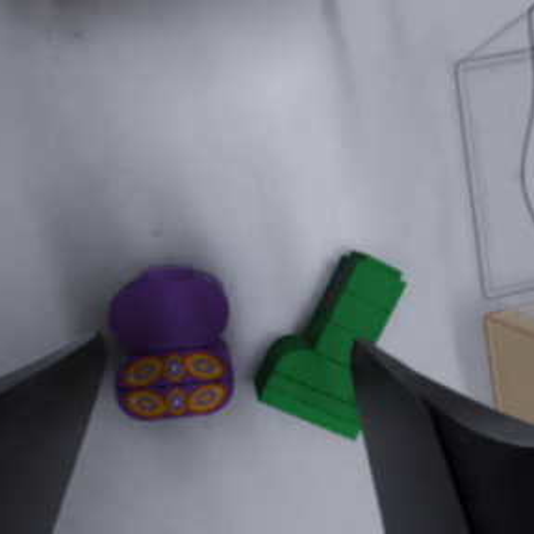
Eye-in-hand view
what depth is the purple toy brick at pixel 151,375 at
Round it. approx. 23 cm
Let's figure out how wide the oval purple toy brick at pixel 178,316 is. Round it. approx. 6 cm
